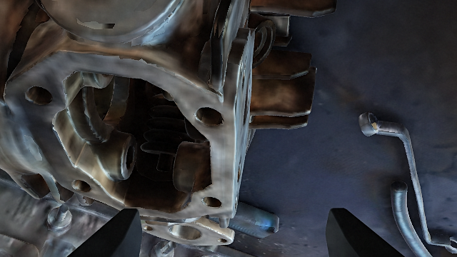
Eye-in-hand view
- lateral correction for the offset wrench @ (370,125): Right.
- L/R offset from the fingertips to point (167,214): Left by 25 millimeters.
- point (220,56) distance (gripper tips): 43 millimeters.
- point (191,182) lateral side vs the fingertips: Left.
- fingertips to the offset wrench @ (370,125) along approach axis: 107 millimeters.
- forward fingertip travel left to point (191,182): 35 millimeters.
